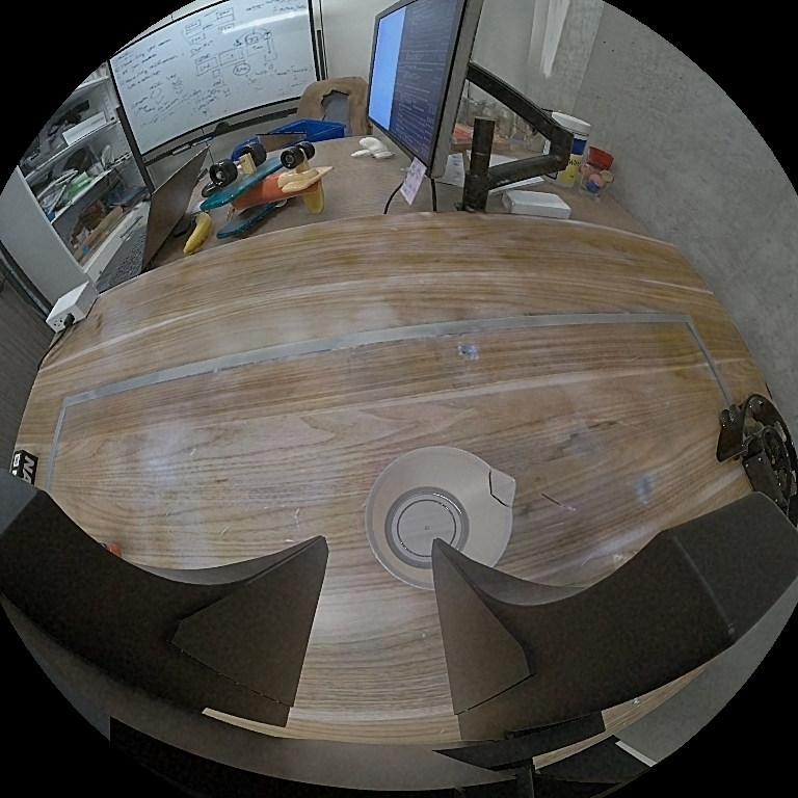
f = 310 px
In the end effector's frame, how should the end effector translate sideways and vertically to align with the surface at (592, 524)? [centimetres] right by 18.3, then down by 9.6
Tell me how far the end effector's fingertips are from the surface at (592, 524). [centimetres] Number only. 21.8
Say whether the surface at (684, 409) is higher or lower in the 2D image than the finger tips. Higher
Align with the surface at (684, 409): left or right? right
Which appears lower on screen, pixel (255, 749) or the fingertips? Pixel (255, 749)
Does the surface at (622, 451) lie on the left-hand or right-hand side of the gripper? right
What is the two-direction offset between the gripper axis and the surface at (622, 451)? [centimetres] right by 23.7, then down by 5.7
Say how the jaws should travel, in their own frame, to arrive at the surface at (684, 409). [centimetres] right by 37.0, then down by 3.1, then forward by 16.0
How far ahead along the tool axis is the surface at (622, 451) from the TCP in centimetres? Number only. 12.5
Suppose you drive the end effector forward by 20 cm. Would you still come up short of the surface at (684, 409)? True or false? False
